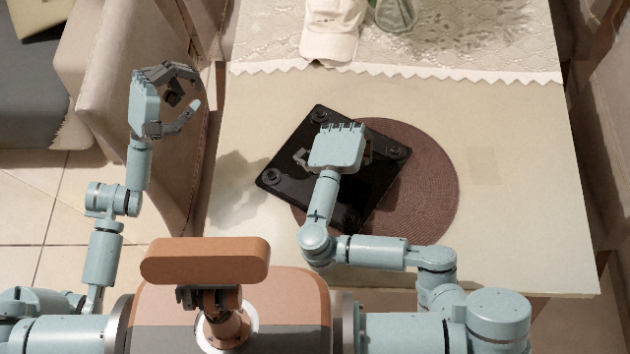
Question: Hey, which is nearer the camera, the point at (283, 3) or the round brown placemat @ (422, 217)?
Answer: The round brown placemat @ (422, 217)

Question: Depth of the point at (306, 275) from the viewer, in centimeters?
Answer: 96 cm

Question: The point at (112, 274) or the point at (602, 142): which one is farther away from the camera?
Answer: The point at (602, 142)

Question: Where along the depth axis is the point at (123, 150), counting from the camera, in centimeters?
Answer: 156 cm

